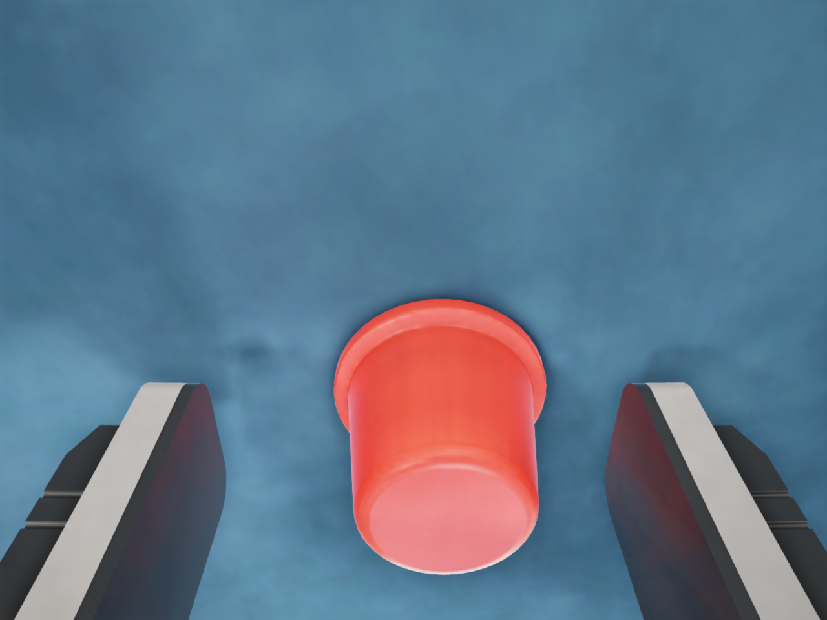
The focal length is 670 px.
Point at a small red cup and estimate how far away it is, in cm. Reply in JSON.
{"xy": [470, 475], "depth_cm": 7.7}
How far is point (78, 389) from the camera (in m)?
0.10
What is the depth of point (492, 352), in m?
0.09
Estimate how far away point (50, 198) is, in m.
0.09
